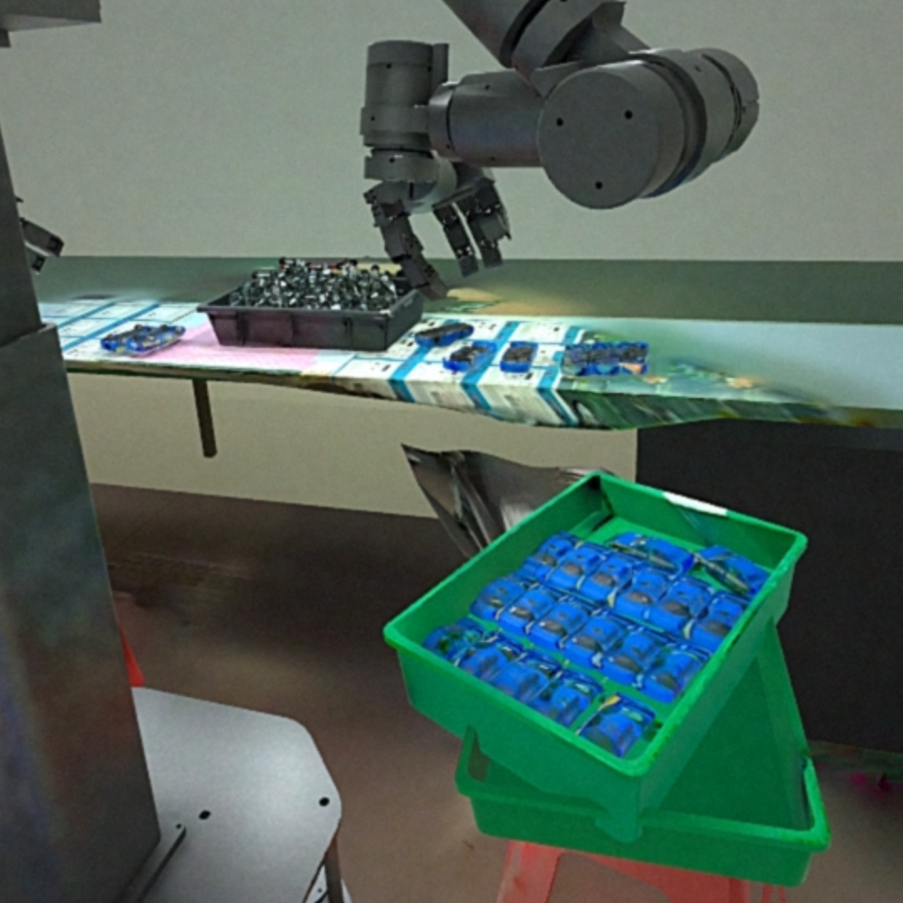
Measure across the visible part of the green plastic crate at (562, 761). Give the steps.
True size ≈ 37.3 cm
Edge pixels: (489, 545), (728, 698)
Size in the image = √((728 - 489)² + (698 - 545)²) = 284 px
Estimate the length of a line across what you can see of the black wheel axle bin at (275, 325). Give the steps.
True size ≈ 46.9 cm
Edge pixels: (211, 324), (423, 313)
Size in the image = √((423 - 211)² + (324 - 313)²) = 212 px
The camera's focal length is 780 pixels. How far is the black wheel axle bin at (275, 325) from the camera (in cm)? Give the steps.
Depth = focal length · true size / size in the image = 780 · 46.9 / 212 = 172.6 cm
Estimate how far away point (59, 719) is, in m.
0.744
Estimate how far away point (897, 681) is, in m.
1.424
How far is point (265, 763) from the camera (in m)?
1.019
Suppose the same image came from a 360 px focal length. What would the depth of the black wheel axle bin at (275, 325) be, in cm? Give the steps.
Depth = focal length · true size / size in the image = 360 · 46.9 / 212 = 79.6 cm
